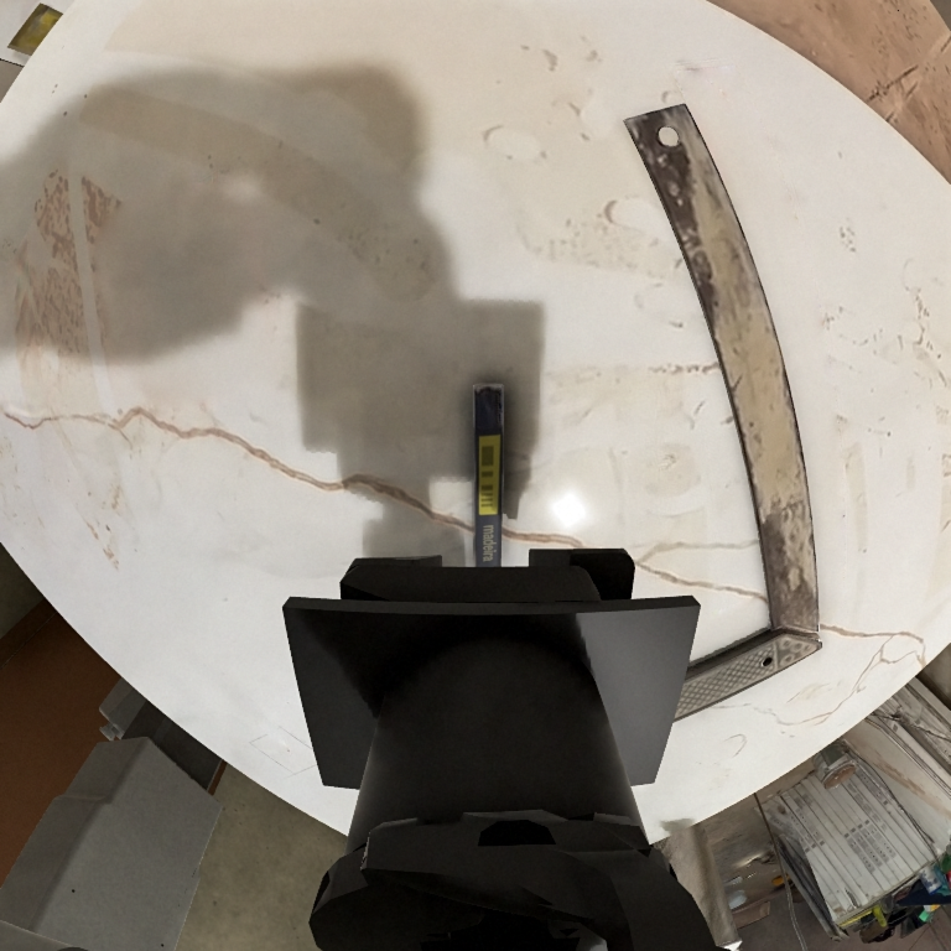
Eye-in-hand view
The arm brings its fingertips to point 603,358 by translating the gripper 5.3 centimeters to the right, 9.2 centimeters up and 1.6 centimeters forward.
Point 224,264 is located 18.8 centimeters from the end effector's fingertips.
The metal try square @ 781,545 lies ahead of the gripper tips, along the gripper axis, by 2.6 centimeters.
